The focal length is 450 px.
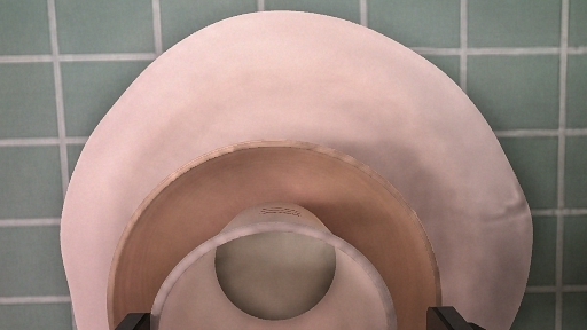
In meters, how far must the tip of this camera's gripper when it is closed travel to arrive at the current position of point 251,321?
0.063

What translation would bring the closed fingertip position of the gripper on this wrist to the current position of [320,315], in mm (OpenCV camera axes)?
(12, 12, 52)

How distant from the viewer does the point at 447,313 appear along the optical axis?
0.425ft

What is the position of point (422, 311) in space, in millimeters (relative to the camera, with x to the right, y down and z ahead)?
(48, 54, 168)

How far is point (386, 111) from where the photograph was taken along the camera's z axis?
20.5 cm

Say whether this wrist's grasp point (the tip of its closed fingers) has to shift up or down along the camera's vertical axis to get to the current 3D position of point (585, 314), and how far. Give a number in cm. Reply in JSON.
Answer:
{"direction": "down", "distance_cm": 2.1}

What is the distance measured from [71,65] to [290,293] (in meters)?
0.146

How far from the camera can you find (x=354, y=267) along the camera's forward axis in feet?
0.544

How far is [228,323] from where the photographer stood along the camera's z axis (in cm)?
19.0

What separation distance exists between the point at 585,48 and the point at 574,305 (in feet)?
0.410

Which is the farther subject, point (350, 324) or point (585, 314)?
point (585, 314)

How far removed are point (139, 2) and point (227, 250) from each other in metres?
0.120

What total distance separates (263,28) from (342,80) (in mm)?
41

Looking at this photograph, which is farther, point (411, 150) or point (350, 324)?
point (411, 150)

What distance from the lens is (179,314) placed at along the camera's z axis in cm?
15.5

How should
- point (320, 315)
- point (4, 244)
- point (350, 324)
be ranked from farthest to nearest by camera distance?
point (4, 244) → point (320, 315) → point (350, 324)

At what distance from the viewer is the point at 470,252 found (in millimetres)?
206

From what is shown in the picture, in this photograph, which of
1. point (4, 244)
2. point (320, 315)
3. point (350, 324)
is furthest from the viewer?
point (4, 244)

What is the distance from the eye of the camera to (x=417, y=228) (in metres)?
0.155

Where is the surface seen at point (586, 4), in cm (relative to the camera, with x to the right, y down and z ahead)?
(13.6, -7.5, 21.0)

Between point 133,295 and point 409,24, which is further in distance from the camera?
point 409,24

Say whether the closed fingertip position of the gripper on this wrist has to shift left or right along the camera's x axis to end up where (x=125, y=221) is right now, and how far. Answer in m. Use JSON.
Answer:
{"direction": "left", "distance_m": 0.076}

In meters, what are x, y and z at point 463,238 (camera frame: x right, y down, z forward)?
(0.079, 0.034, 0.208)

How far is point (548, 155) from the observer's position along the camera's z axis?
0.217 metres

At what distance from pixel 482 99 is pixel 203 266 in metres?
0.148

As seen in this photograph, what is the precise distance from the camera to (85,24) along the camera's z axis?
0.684ft
